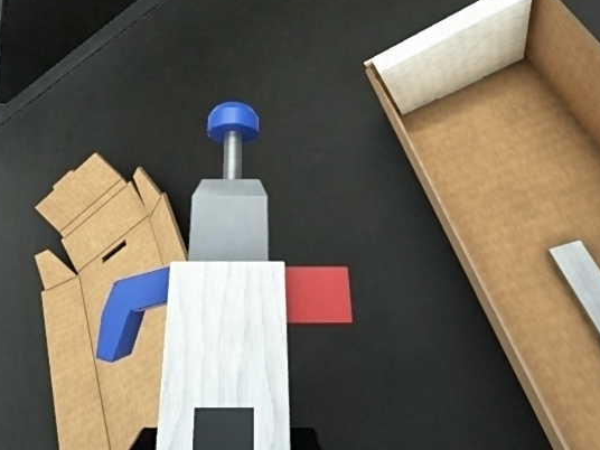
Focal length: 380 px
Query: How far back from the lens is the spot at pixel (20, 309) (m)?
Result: 0.304 meters
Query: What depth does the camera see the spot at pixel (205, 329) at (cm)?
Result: 8.6 centimeters
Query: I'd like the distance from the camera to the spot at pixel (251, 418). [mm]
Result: 85 millimeters
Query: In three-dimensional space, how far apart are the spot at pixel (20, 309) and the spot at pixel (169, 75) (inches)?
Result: 8.9 inches
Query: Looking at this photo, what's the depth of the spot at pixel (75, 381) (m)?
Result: 0.255 meters
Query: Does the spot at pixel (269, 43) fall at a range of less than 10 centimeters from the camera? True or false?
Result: false
